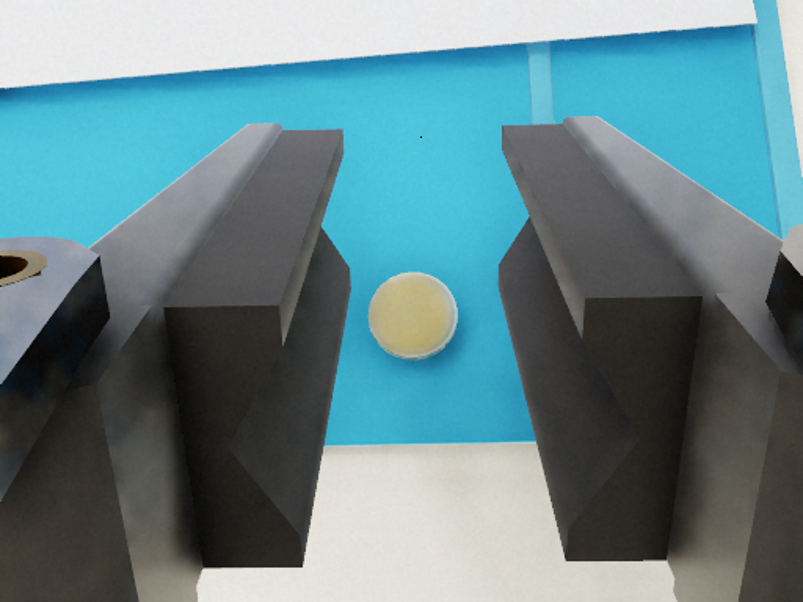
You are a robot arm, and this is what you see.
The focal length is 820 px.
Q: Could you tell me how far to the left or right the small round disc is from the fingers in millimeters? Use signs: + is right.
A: -3
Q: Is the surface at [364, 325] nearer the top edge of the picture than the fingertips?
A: no
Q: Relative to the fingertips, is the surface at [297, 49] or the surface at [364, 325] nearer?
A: surface at [364, 325]
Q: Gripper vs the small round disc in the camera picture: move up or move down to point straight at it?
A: down
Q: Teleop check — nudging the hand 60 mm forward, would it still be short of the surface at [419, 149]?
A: no
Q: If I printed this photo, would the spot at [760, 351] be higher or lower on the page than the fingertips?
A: lower
